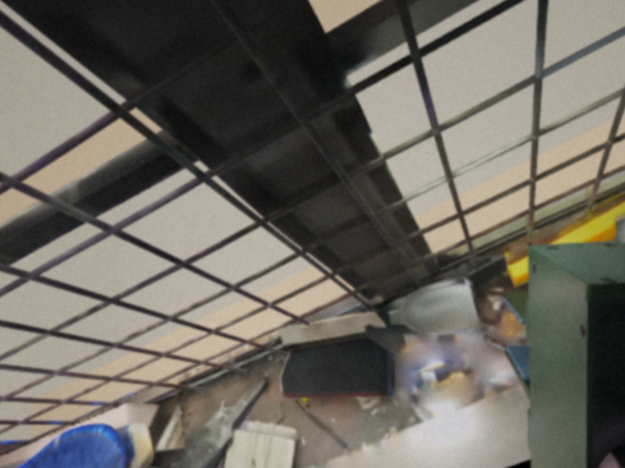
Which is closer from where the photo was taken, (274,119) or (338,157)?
(274,119)

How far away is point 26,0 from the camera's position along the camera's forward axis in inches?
4.78

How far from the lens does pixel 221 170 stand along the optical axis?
0.657 feet

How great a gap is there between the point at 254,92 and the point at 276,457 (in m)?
0.355

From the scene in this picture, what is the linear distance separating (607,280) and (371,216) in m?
0.134

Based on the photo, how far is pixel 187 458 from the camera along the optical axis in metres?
0.446

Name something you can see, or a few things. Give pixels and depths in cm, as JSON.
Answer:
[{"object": "metal grille", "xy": [23, 174], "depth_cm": 17.0}]

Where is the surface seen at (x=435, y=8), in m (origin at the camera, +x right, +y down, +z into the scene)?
(0.045, -0.082, 0.163)

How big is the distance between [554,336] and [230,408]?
0.352m

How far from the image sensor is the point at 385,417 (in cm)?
40.1

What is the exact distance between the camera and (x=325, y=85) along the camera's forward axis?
177 mm

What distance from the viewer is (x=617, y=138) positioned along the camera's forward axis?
28.7 cm

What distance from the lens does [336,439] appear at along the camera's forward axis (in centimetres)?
41.1

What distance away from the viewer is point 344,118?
196 millimetres

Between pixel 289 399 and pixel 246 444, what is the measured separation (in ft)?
0.187

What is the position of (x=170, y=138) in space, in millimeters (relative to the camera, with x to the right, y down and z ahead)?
(-58, -39, 185)

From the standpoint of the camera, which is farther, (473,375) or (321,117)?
(473,375)

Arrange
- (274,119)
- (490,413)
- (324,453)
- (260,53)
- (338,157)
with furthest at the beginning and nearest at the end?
(324,453) → (490,413) → (338,157) → (274,119) → (260,53)
